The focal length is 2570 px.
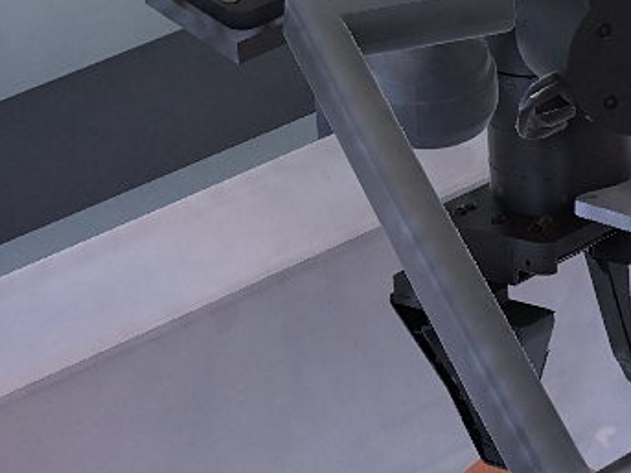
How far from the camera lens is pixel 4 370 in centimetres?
104.5

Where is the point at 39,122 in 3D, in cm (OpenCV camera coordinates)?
(-25.2, -10.4, 234.2)

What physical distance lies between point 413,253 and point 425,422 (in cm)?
38.2

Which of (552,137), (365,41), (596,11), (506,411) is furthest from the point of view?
(552,137)

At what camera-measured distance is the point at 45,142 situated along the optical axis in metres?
2.356

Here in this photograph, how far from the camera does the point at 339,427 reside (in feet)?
3.674

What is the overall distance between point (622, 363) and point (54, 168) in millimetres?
1341

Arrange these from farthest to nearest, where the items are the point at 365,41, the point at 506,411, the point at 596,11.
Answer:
the point at 596,11, the point at 365,41, the point at 506,411

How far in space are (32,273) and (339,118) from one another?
1.086 feet

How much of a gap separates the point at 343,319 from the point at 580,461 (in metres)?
0.403

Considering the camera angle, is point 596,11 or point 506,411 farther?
point 596,11

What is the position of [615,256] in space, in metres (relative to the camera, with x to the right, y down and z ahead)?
(0.118, 0.008, 1.015)

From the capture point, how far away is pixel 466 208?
39.85 inches

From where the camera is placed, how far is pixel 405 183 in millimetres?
771

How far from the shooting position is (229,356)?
1.086m

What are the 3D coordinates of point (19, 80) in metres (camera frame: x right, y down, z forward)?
(-0.266, -0.140, 2.305)

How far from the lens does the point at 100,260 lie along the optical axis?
3.624 ft

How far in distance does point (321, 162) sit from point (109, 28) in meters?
1.207

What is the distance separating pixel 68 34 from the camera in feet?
7.591

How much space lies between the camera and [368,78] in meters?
0.794

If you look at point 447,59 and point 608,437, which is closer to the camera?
point 447,59

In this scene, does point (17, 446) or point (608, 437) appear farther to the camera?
point (608, 437)

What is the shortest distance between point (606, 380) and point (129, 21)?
4.078ft
